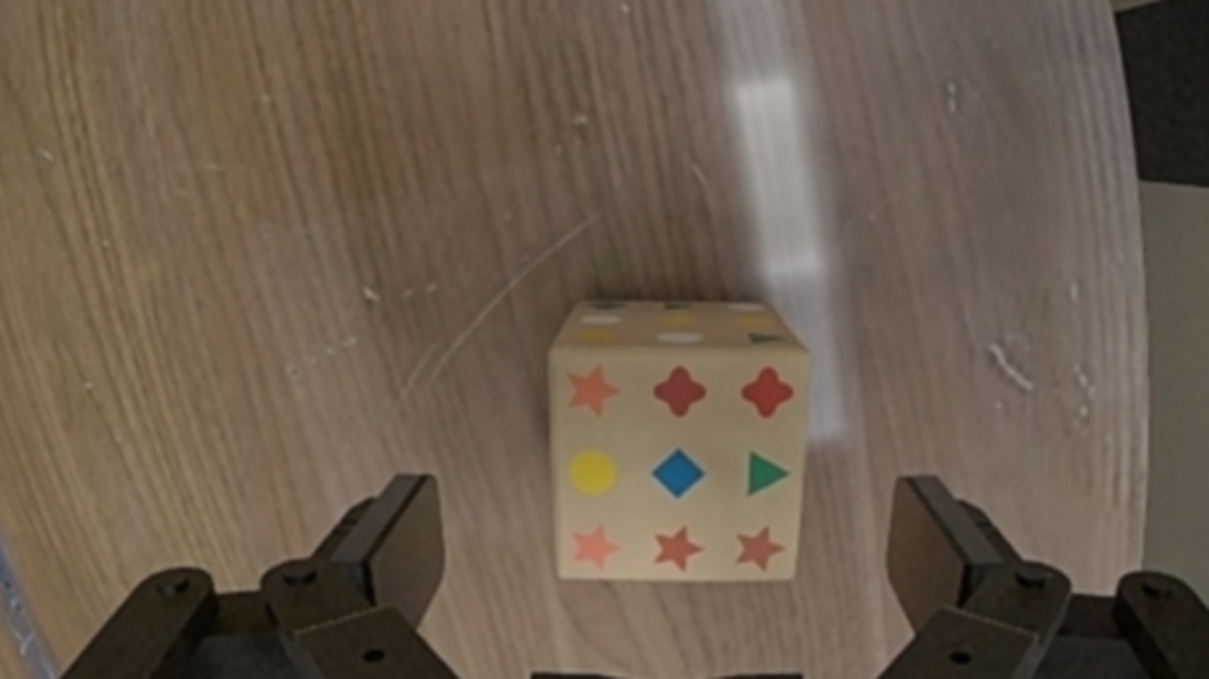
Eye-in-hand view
1. open gripper how much for the multicoloured puzzle cube at pixel (675, 441)? Answer in meters.
Around 0.057 m.
2. Looking at this photo, what's the depth of the multicoloured puzzle cube at pixel (675, 441)? Answer in meters.
Around 0.175 m.
